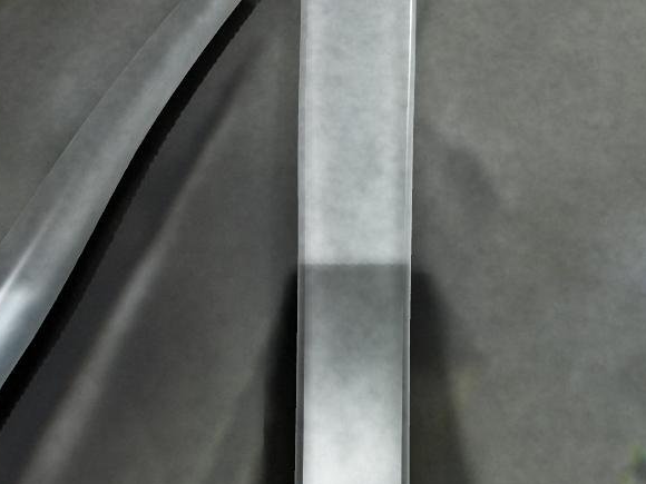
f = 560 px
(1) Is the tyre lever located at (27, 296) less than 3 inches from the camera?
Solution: No
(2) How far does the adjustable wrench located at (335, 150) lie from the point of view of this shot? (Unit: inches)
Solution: Roughly 4.4 inches
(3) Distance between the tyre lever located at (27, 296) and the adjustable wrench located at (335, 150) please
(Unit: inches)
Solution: Roughly 2.5 inches
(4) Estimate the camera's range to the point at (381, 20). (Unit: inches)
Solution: Roughly 4.8 inches
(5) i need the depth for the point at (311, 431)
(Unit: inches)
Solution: Roughly 3.8 inches
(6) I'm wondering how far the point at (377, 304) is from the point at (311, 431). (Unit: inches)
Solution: Roughly 1.0 inches
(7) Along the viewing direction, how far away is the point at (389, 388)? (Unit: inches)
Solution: Roughly 3.9 inches
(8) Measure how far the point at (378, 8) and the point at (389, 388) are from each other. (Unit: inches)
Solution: Roughly 3.2 inches
